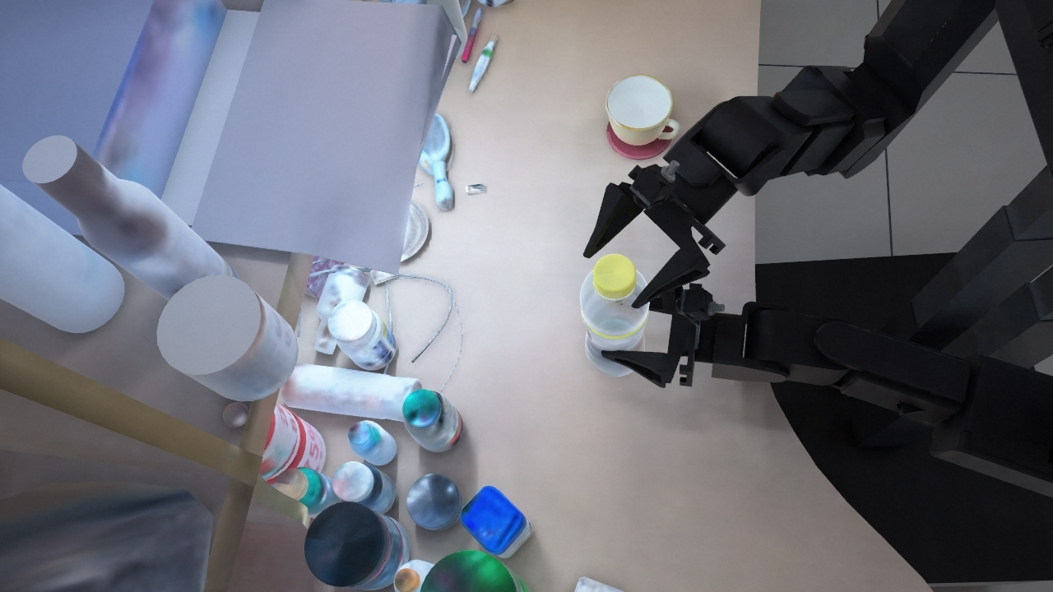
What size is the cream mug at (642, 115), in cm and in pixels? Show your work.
Physical size ≈ 9.5 cm
Edge pixels: (632, 74), (649, 142)
Size in pixels = √((649 - 632)² + (142 - 74)²) = 70 px
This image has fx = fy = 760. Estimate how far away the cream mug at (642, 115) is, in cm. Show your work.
Depth = focal length × physical size / size in pixels = 760 × 9.5 / 70 = 103.1 cm
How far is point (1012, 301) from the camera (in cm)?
84.0
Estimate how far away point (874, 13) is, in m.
2.037
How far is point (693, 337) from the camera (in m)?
0.811
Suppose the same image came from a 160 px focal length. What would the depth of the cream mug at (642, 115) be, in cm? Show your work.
Depth = focal length × physical size / size in pixels = 160 × 9.5 / 70 = 21.7 cm
